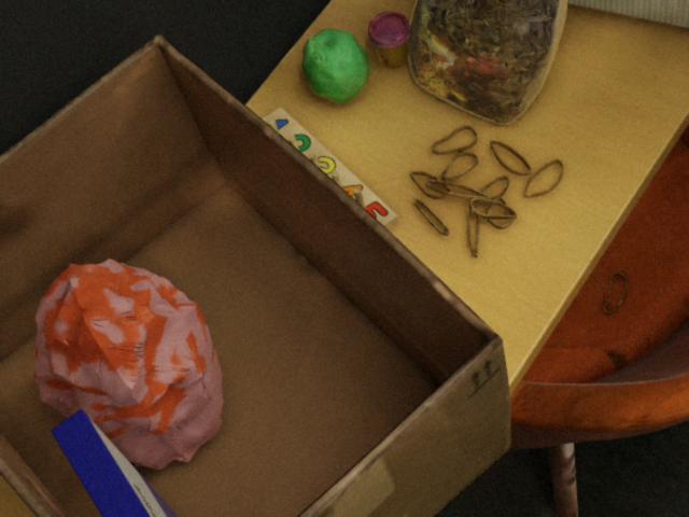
Estimate the distance that separates point column 489, row 267 and the green ball at column 350, row 68. Use feet. A rough figure will do.
Answer:
1 foot.
Quick one: depth of the pink orange bag at column 158, row 391 (feet)? A rough figure will do.
Answer:
3 feet.
Estimate the camera's range to the green ball at column 350, row 68. Use feet. A rough figure will do.
Answer:
4 feet.
I wonder if point column 244, row 473 is further away from the camera than the small pink-lidded container at column 391, row 58. Answer yes or no.
Answer:
No.
Tell me which of point column 16, row 446 and point column 565, row 375 sits nearer to the lens.
Answer:
Point column 16, row 446.
distance camera point column 367, row 516
Use feet. A rough figure will do.
Answer:
3 feet.
How far is point column 489, row 267 from where the picture was taken (feet)? A rough figure will do.
Answer:
4 feet.
